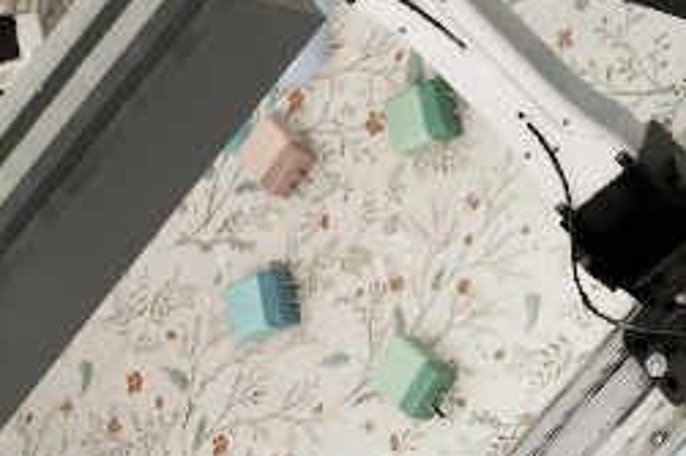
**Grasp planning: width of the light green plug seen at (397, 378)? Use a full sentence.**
The true width of the light green plug seen at (397, 378) is 5 centimetres.

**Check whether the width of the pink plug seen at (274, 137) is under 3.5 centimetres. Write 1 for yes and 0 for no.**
0

